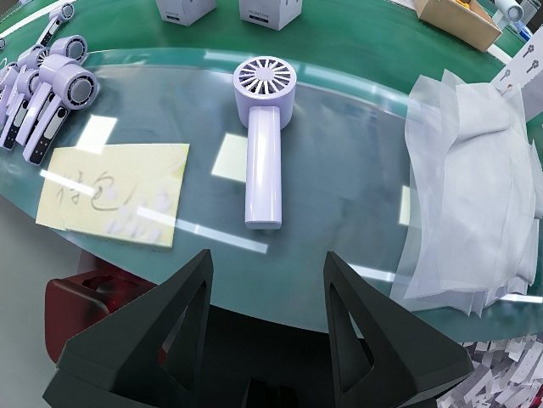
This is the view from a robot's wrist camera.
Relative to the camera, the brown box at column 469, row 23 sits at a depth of 10.6 inches.
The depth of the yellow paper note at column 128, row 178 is 8.9 inches.
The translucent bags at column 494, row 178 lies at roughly 6.3 inches from the camera.
